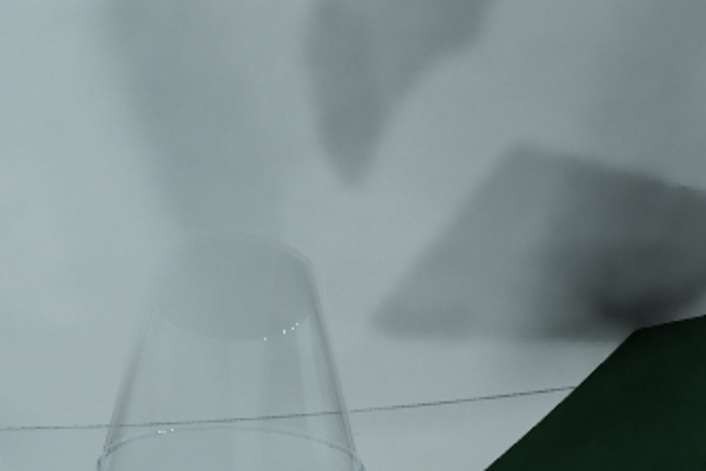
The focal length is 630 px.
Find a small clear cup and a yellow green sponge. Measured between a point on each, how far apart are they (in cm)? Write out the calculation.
Small clear cup: at (244, 305), depth ~ 12.9 cm
Yellow green sponge: at (641, 434), depth ~ 12.6 cm
Difference in the image plane ~ 9.6 cm
Depth difference = 12.9 - 12.6 = 0.3 cm
Total distance = sqrt(difference in the image plane**2 + depth difference**2) = sqrt(9.6**2 + 0.3**2) = 9.6 cm
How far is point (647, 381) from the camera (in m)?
0.15
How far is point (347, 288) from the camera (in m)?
0.16
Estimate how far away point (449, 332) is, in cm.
18.2
